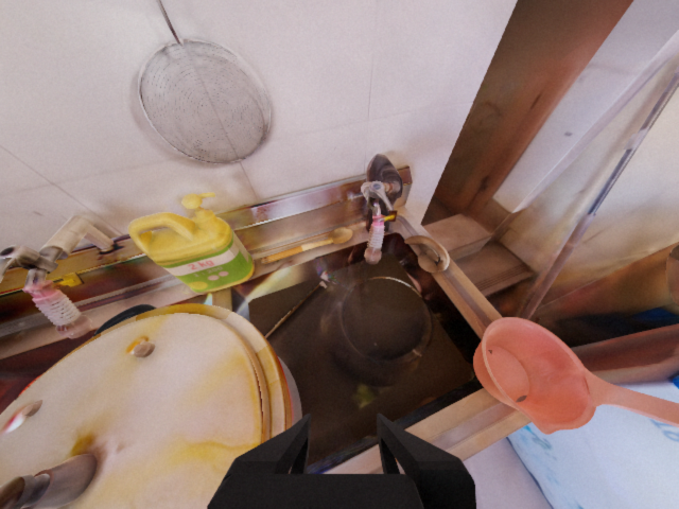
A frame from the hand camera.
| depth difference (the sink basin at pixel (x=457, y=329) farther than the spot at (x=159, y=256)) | 10.8 centimetres. |
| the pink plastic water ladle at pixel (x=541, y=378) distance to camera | 36.3 centimetres. |
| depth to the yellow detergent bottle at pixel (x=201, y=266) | 42.7 centimetres. |
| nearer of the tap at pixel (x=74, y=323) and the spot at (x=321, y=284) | The tap at pixel (x=74, y=323). |
